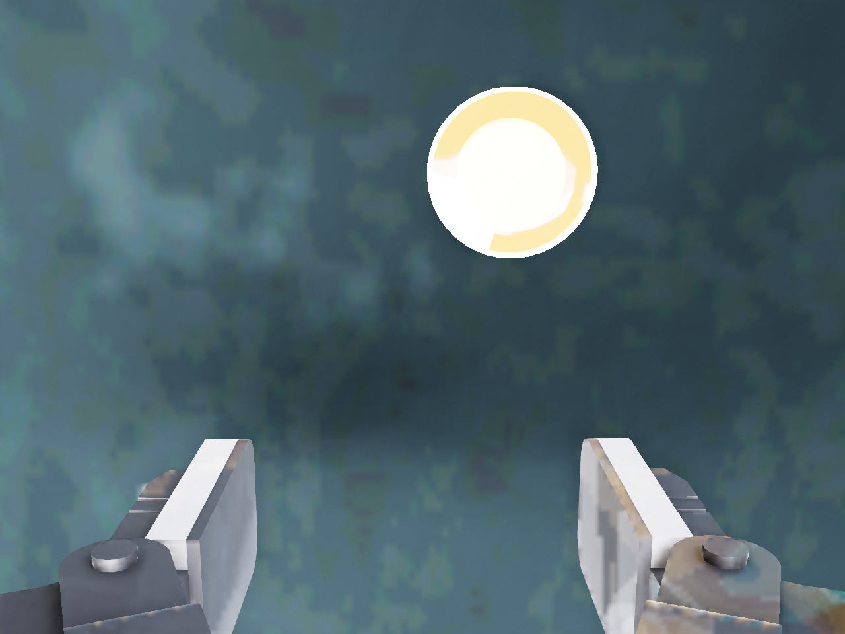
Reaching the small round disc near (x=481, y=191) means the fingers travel 0.4 inches right, 1.8 inches up and 1.1 inches forward.
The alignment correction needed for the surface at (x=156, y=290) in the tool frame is 1.9 inches left and 1.1 inches up.
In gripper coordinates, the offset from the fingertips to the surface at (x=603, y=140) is 1.3 inches right, 2.1 inches up and 1.3 inches forward.
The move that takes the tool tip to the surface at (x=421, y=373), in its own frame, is 0.0 inches right, 0.4 inches up and 1.3 inches forward.
